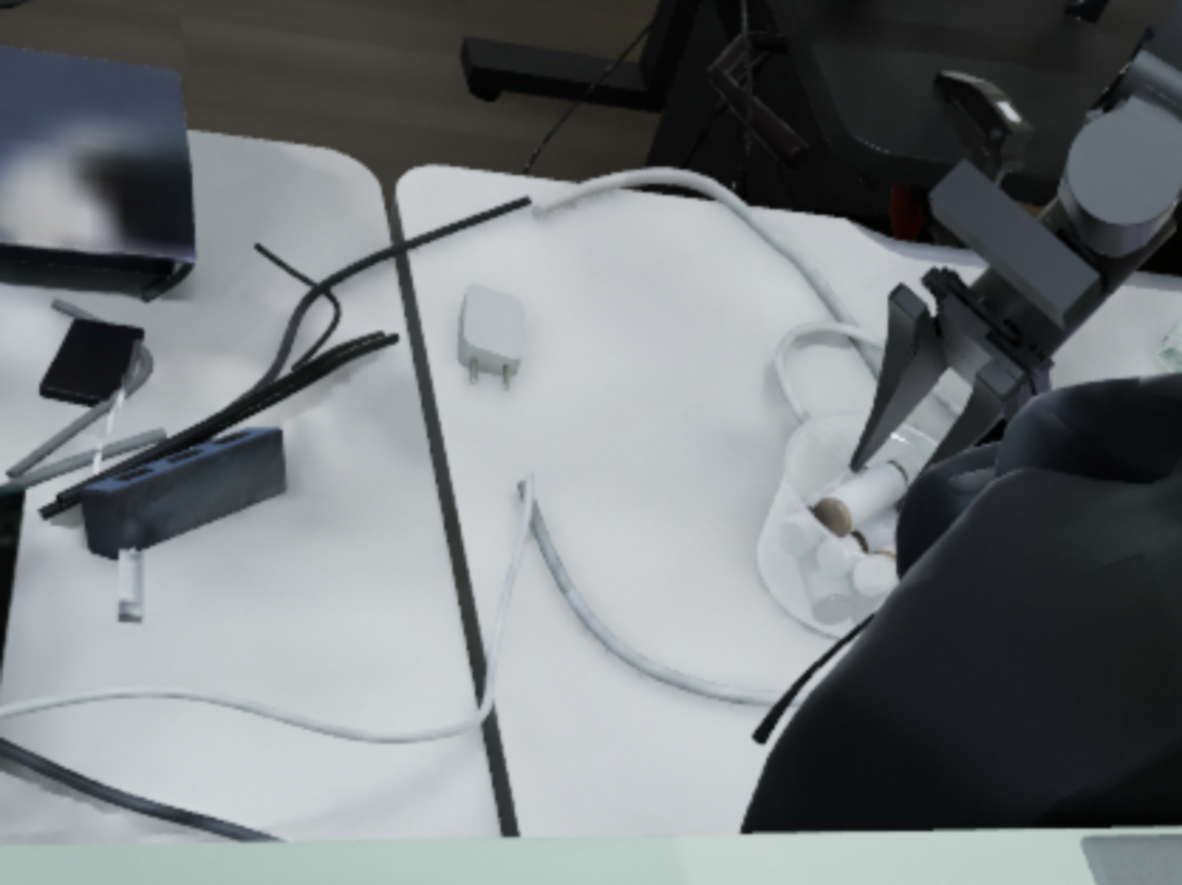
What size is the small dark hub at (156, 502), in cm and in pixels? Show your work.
True size ≈ 10.8 cm
Endpoints: (85, 529), (285, 454)
Size in the image = sqrt((285 - 85)^2 + (529 - 454)^2) = 214 px
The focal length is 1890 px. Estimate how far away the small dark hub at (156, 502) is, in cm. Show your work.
Depth = focal length * true size / size in the image = 1890 * 10.8 / 214 = 95.4 cm
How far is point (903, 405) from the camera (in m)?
1.03
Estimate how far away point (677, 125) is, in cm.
201.8
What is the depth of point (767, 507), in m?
1.09
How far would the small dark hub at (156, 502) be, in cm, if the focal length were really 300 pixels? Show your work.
Depth = focal length * true size / size in the image = 300 * 10.8 / 214 = 15.1 cm
